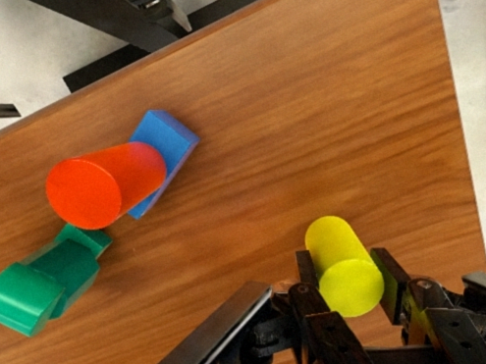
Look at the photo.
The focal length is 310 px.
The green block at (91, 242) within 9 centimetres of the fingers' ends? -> nope
